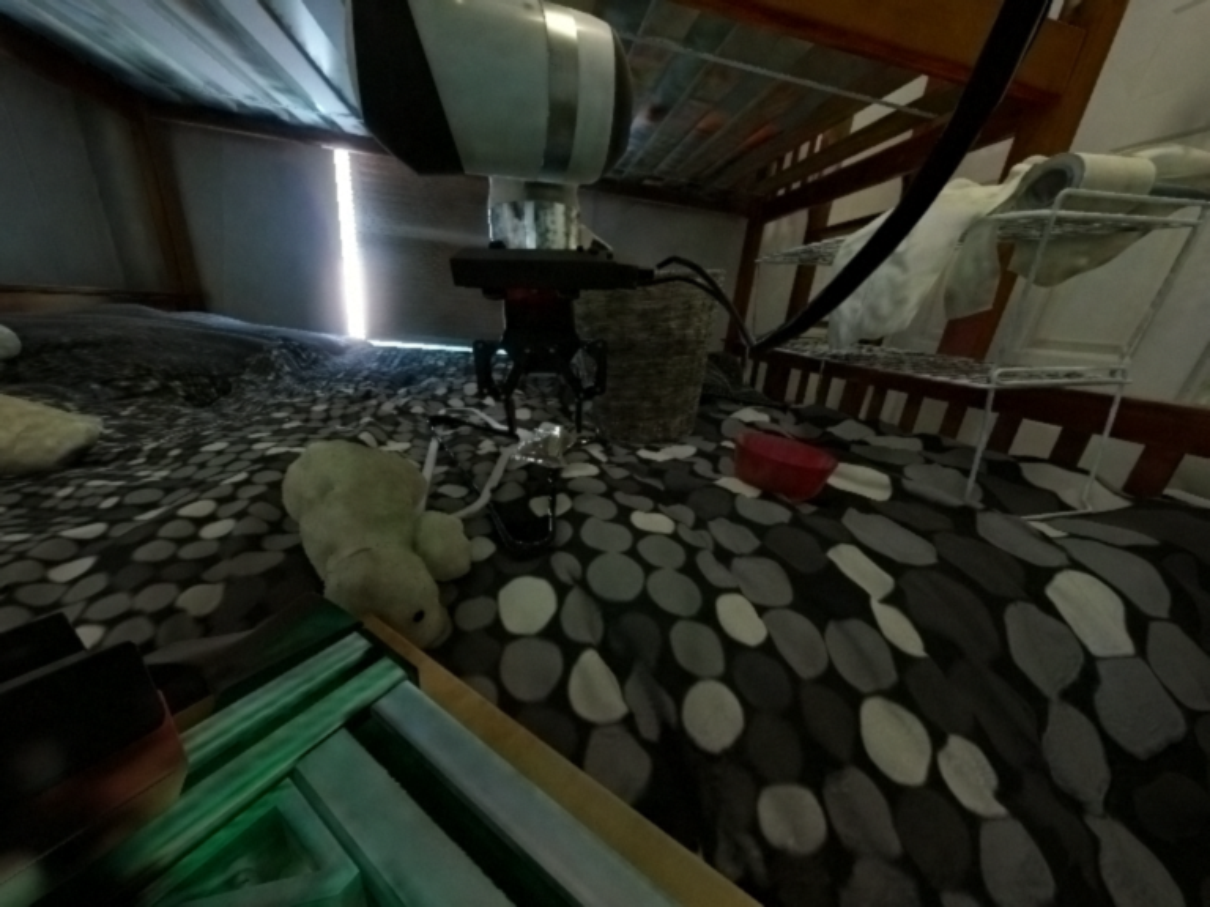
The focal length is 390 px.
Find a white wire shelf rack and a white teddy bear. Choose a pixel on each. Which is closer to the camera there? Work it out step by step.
White wire shelf rack: at (916, 362), depth ≈ 66.5 cm
White teddy bear: at (399, 559), depth ≈ 24.9 cm
Compare the depths: 24.9 < 66.5
Closer: white teddy bear
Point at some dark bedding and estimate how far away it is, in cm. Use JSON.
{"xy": [107, 337], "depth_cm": 66.2}
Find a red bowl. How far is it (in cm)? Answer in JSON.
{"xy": [771, 465], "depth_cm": 43.0}
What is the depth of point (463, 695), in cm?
18.3
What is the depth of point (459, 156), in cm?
25.9
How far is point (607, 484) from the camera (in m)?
0.429
